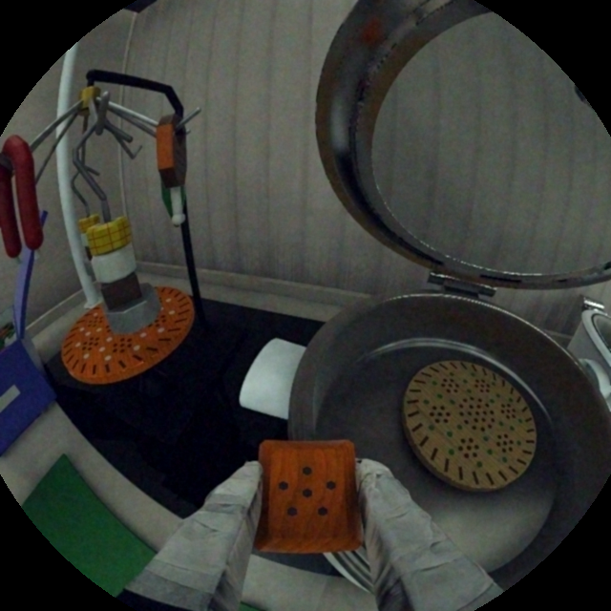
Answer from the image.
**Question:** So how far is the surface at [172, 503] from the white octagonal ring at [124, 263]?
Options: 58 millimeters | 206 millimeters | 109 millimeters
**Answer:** 206 millimeters

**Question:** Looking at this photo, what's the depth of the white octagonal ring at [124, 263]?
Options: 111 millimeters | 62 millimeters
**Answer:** 111 millimeters

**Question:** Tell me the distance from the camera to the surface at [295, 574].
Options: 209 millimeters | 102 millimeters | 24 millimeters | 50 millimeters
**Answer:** 102 millimeters

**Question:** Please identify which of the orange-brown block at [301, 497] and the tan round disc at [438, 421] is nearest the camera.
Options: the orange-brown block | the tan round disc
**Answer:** the orange-brown block

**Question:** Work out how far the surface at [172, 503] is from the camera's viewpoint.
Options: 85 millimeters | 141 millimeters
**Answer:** 141 millimeters

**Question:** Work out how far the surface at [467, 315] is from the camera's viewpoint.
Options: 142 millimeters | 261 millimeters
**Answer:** 261 millimeters

